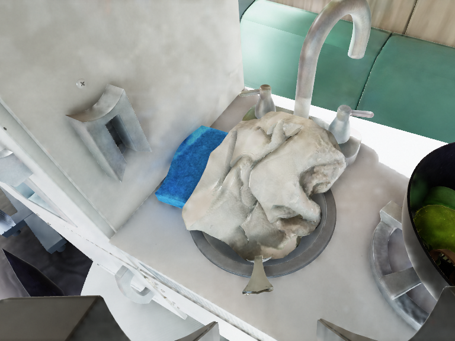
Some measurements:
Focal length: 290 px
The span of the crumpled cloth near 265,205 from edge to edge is 5.6 in.
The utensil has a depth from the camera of 8.2 in.
